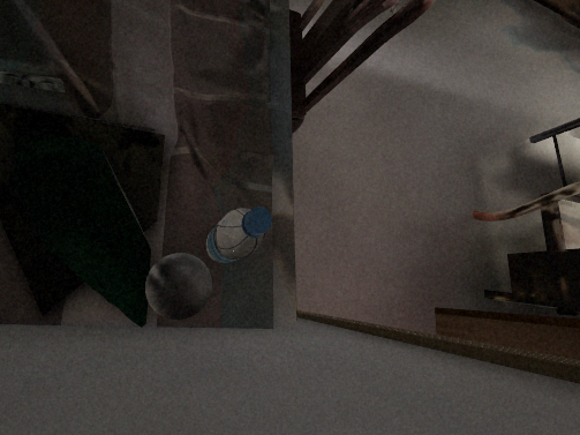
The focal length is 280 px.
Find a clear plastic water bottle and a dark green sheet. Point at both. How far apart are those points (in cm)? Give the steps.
Clear plastic water bottle: at (246, 240), depth ≈ 34.5 cm
Dark green sheet: at (51, 187), depth ≈ 41.7 cm
Difference in the image plane ≈ 30.4 cm
Depth difference = 41.7 - 34.5 = 7.2 cm
Straight-line distance = √(difference in the image plane² + depth difference²) = √(30.4² + 7.2²) = 31.2 cm
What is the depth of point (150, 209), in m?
0.484
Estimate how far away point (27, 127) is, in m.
0.453
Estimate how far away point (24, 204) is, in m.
0.411
